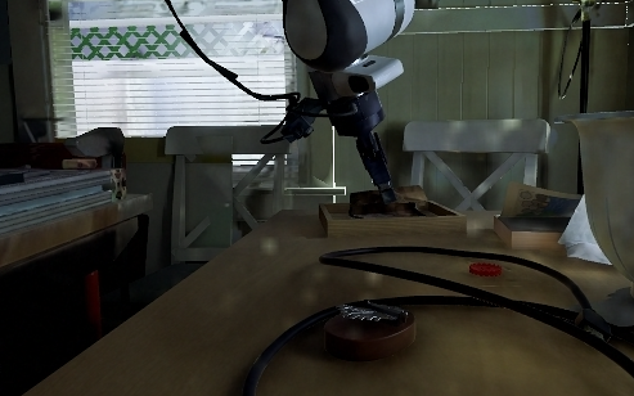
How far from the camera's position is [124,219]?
613 mm

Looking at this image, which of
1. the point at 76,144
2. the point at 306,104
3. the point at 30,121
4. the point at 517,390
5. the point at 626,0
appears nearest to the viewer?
the point at 517,390

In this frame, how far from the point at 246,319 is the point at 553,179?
141.9 cm

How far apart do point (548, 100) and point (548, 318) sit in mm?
1377

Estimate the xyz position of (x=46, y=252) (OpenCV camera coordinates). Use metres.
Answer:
(-0.245, 0.049, 0.468)

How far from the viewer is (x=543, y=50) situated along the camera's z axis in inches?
59.23

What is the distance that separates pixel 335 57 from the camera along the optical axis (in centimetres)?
54.4

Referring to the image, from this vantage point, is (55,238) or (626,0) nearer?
(55,238)

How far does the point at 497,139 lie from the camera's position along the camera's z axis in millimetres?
1359

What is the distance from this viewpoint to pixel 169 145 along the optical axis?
158.6cm

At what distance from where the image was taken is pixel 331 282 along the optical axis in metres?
0.489

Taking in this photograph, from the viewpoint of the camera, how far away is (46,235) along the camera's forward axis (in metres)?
0.467

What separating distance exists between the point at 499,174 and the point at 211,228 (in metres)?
0.883

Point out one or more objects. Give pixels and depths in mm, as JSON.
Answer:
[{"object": "chair", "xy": [439, 139], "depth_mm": 1442}, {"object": "black cable", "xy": [589, 327], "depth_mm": 329}]

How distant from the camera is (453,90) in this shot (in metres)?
1.558

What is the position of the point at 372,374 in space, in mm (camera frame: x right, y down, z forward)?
(33, 106, 301)

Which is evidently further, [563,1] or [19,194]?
[563,1]

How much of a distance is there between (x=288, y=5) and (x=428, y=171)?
1136 millimetres
